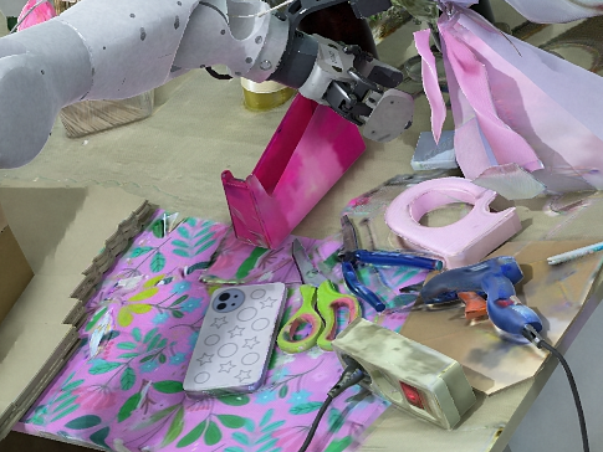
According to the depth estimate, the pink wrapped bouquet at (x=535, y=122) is 2.78 meters from the camera.
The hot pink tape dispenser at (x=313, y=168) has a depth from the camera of 2.94 meters.
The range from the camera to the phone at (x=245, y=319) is 2.82 meters.
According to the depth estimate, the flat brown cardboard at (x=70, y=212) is 3.05 meters from the camera.
